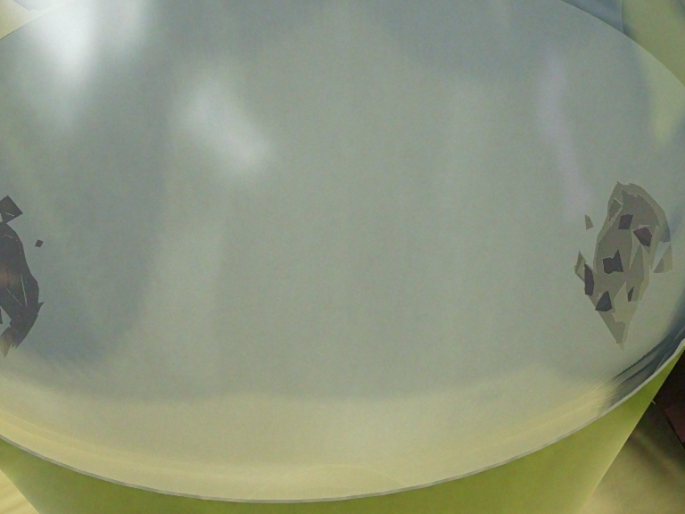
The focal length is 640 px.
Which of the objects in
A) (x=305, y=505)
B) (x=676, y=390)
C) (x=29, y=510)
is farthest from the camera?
(x=29, y=510)

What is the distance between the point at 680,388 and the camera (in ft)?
0.182

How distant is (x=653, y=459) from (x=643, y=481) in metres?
0.012

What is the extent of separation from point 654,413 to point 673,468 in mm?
25

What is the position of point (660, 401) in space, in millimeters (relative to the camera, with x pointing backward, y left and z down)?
(-58, -29, 13)

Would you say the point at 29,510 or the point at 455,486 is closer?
the point at 455,486

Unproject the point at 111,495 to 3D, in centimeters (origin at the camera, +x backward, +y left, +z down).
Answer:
(-3.2, 1.2, 1.2)

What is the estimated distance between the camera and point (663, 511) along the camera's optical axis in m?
0.251

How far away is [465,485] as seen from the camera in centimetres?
3.1

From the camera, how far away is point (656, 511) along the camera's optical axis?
9.87 inches

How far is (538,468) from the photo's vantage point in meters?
0.034

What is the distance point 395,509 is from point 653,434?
0.282m

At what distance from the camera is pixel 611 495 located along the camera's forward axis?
0.255 metres

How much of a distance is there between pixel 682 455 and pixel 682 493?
0.67 inches

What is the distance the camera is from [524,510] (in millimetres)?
38

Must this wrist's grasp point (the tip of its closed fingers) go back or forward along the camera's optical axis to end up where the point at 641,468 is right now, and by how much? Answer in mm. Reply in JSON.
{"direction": "forward", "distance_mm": 188}

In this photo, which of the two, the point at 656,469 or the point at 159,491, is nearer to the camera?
the point at 159,491

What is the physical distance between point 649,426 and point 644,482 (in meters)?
0.027

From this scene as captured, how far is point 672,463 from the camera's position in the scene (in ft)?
0.868

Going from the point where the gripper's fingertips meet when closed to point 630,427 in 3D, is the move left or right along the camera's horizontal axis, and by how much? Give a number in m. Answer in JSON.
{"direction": "right", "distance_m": 0.022}

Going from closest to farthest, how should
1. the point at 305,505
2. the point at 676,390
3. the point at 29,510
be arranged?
the point at 305,505
the point at 676,390
the point at 29,510

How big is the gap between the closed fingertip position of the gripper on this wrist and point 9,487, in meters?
0.242

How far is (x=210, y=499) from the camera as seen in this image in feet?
0.099

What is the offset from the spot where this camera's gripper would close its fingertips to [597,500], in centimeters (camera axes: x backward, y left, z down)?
(-17.8, -10.4, 10.1)

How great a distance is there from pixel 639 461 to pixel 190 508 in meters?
0.277

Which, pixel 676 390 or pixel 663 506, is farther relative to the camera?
pixel 663 506

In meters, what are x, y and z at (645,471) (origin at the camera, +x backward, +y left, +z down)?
(-0.262, -0.123, 0.087)
